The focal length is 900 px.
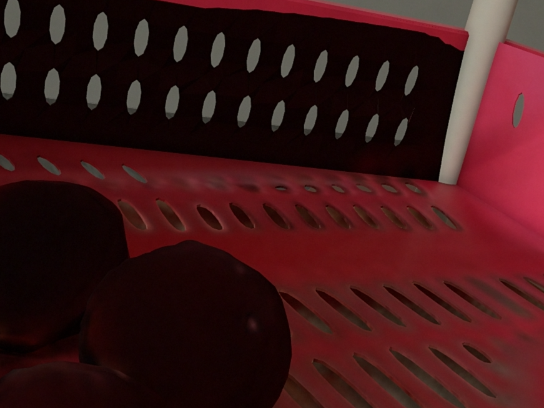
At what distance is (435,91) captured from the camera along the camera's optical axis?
56.4 centimetres

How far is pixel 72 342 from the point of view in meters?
0.283

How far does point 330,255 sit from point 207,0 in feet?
0.511

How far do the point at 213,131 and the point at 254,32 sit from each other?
0.060m

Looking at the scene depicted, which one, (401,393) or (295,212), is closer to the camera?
(401,393)

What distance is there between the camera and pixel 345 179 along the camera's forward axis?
538 mm

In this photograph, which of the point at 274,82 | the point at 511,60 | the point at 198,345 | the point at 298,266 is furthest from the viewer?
the point at 511,60

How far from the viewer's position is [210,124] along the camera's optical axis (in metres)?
0.508

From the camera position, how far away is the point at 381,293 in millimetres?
382

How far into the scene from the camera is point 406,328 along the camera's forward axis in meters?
0.354

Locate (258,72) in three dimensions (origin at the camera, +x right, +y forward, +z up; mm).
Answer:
(-7, 507, 74)

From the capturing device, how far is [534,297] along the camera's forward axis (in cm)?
42.3

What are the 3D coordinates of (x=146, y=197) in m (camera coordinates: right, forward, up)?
(-0.059, 0.426, 0.003)

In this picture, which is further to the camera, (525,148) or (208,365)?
(525,148)

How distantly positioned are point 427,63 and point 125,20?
0.194m

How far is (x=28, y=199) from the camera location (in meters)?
0.261

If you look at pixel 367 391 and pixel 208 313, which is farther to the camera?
pixel 367 391

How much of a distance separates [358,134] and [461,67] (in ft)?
0.265

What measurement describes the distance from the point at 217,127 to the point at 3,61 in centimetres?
12.3

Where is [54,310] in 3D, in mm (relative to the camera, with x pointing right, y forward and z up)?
(-61, 254, -30)

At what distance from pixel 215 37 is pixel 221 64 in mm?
18

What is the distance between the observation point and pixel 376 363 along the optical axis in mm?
319

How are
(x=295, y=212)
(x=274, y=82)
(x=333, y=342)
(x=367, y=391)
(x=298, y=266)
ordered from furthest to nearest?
(x=274, y=82) > (x=295, y=212) > (x=298, y=266) > (x=333, y=342) > (x=367, y=391)
